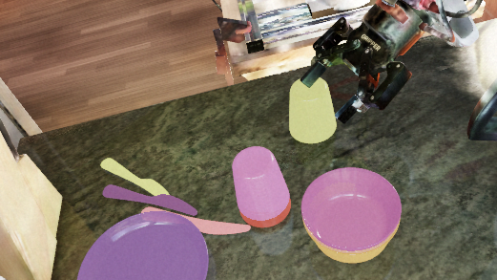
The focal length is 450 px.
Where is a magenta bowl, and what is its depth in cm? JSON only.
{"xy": [371, 207], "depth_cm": 60.1}
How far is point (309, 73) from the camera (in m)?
0.654
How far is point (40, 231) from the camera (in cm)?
65.2
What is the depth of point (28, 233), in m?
0.619
